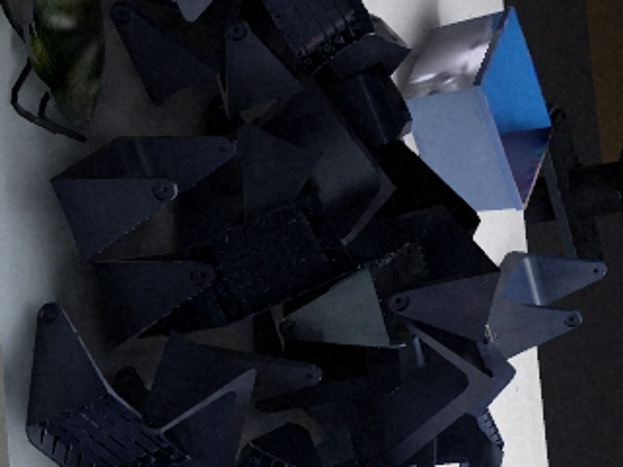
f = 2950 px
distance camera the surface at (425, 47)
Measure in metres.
The distance between the lens and the surface at (425, 47) is 3.10 m.
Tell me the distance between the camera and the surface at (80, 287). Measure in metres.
The distance between the camera and the surface at (80, 287) comes out to 2.30 m.
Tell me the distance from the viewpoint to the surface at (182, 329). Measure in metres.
The surface at (182, 329) appears at a camera distance of 2.35 m.
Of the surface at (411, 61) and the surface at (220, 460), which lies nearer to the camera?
Comparing the surface at (411, 61) and the surface at (220, 460), the smaller distance from the camera belongs to the surface at (220, 460).
